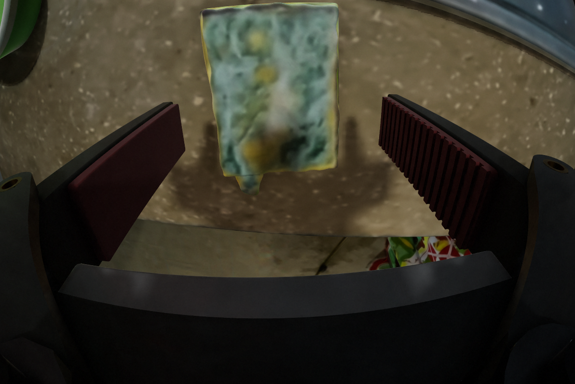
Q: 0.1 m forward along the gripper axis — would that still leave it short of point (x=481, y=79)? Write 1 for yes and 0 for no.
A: 0
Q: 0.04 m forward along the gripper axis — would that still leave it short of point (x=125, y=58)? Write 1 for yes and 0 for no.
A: 1
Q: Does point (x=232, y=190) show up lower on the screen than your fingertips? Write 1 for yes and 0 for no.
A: 1.
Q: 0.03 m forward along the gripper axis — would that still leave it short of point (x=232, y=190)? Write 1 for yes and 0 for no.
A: 1
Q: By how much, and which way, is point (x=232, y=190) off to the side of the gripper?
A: Left 0.039 m.
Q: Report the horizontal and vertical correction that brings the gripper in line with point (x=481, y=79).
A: Right 0.162 m and up 0.017 m.
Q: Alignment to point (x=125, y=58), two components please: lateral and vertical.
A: Left 0.113 m and up 0.029 m.
